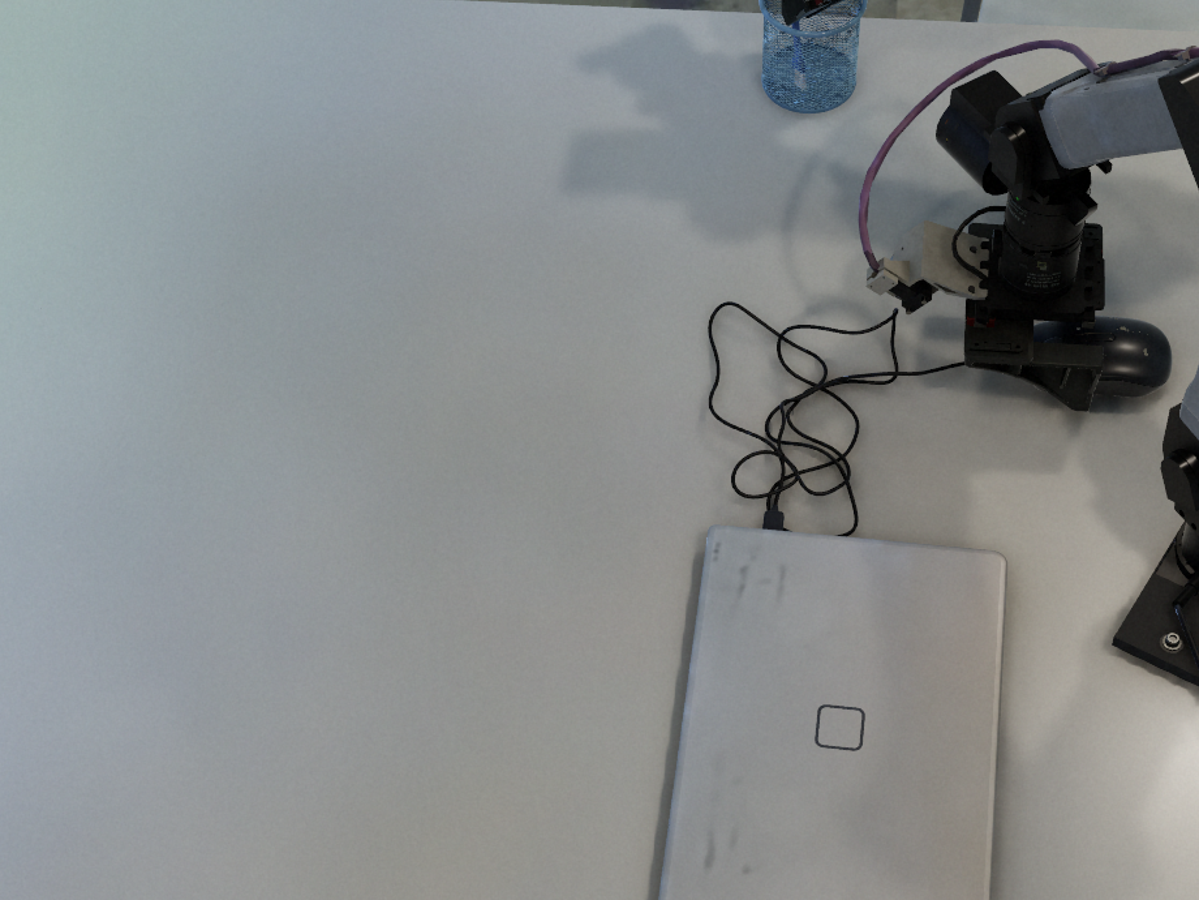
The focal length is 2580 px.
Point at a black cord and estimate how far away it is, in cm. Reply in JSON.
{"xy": [780, 483], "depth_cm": 192.9}
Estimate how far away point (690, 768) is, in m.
1.777
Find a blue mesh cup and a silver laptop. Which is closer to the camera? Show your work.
Blue mesh cup: at (826, 68), depth ≈ 213.6 cm
Silver laptop: at (790, 652), depth ≈ 182.9 cm
Depths: 182.9 < 213.6
Closer: silver laptop
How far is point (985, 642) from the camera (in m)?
1.825
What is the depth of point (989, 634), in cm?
182.9
